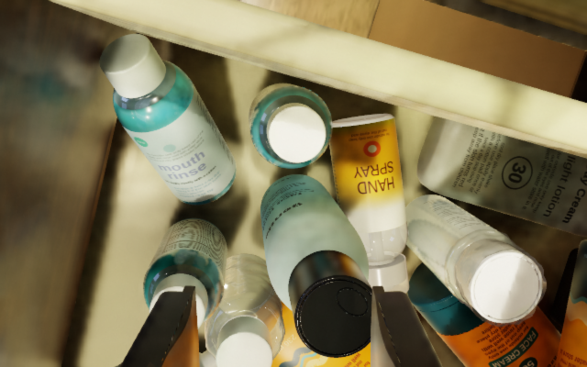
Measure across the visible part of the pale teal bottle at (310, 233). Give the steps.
Actual size ≈ 3.6 cm
Edges: (265, 251), (348, 219)
Size in the image = √((348 - 265)² + (251 - 219)²) = 89 px
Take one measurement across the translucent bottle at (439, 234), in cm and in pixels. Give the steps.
Actual size ≈ 3.4 cm
Edges: (422, 261), (459, 206)
Size in the image = √((459 - 422)² + (261 - 206)²) = 66 px
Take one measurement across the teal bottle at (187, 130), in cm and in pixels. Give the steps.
Actual size ≈ 3.5 cm
Edges: (144, 156), (211, 116)
Size in the image = √((211 - 144)² + (156 - 116)²) = 78 px
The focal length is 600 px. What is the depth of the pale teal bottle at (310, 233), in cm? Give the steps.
Depth = focal length × actual size / size in the image = 600 × 3.6 / 89 = 24.3 cm
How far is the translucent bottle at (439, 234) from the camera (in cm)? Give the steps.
Depth = focal length × actual size / size in the image = 600 × 3.4 / 66 = 30.9 cm
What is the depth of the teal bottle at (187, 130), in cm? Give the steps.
Depth = focal length × actual size / size in the image = 600 × 3.5 / 78 = 26.9 cm
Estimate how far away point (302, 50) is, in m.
0.156
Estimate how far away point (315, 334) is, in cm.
18.5
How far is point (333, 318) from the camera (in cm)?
18.4
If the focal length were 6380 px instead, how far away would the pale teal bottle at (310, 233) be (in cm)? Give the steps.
Depth = focal length × actual size / size in the image = 6380 × 3.6 / 89 = 258.1 cm
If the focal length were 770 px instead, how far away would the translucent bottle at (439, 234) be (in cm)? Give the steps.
Depth = focal length × actual size / size in the image = 770 × 3.4 / 66 = 39.7 cm
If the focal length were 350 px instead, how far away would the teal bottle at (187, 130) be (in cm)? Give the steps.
Depth = focal length × actual size / size in the image = 350 × 3.5 / 78 = 15.7 cm
